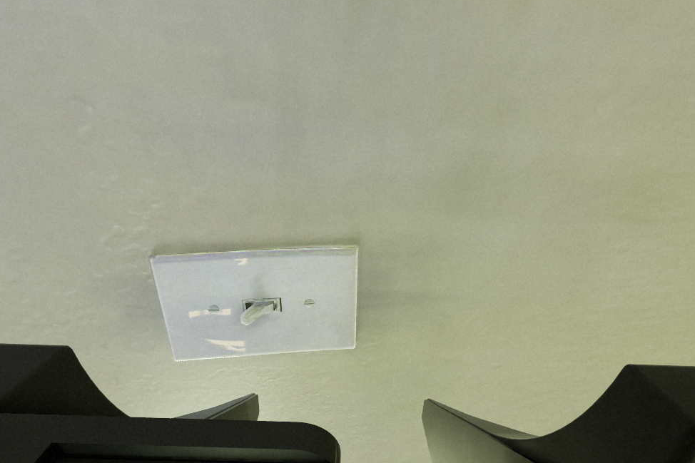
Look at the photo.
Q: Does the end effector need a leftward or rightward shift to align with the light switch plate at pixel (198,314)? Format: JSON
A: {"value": "left"}
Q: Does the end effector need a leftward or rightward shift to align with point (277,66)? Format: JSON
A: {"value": "left"}
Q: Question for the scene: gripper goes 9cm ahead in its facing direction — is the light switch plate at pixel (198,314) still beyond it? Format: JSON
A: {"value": false}
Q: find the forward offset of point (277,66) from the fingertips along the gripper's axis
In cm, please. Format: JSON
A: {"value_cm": 7.4}
